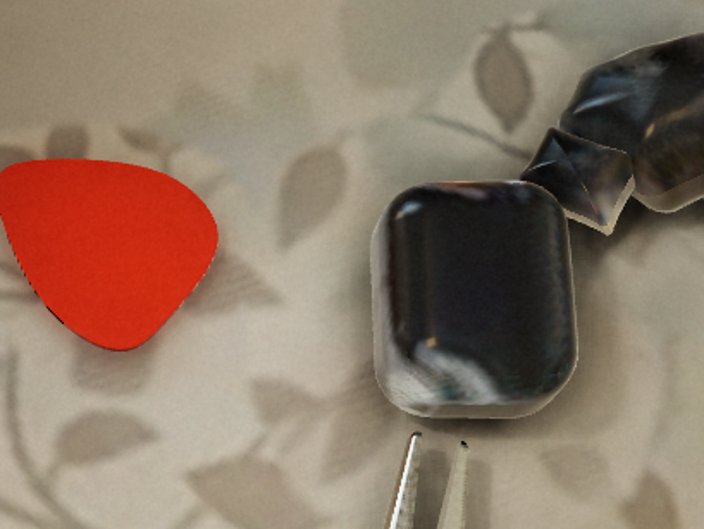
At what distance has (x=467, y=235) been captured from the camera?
22.2 centimetres

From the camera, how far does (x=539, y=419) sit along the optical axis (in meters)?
0.233

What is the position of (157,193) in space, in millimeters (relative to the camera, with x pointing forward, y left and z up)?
(236, 27, 10)

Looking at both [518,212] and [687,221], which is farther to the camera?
[687,221]

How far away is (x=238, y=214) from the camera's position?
0.783ft

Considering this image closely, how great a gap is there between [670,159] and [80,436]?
0.086 meters

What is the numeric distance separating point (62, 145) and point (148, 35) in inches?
0.84

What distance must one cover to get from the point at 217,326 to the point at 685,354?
64 millimetres

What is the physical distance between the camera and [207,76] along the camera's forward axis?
0.806 ft

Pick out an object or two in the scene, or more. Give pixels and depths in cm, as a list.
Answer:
- small black box [465,340]: 21.7 cm
- red guitar pick [73,245]: 23.1 cm

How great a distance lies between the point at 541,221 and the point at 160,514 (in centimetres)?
6.2

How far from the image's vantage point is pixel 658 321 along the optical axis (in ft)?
0.791

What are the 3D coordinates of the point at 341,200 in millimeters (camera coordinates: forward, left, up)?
(241, 1, 9)

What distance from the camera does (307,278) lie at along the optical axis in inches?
9.31

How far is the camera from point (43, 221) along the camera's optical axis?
232 mm

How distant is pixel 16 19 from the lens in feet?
0.804
